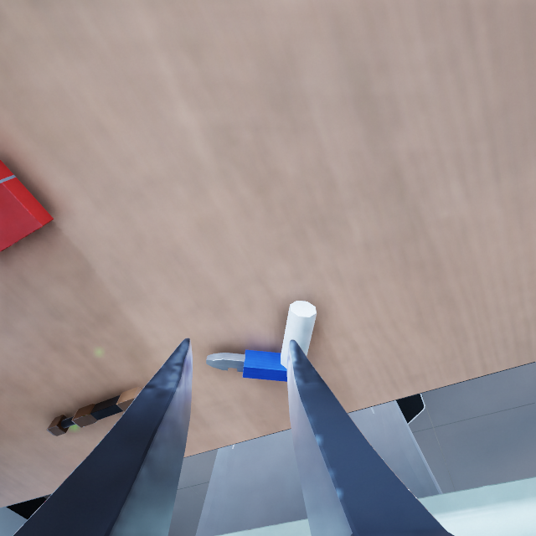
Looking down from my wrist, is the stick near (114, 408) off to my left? yes
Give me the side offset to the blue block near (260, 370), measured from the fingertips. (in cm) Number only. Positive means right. 0.6
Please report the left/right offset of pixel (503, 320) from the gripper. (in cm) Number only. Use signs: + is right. 12.4
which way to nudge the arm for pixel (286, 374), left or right right
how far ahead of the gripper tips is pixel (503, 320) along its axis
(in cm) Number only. 4.1
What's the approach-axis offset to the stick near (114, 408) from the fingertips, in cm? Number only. 4.2
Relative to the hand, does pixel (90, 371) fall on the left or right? left
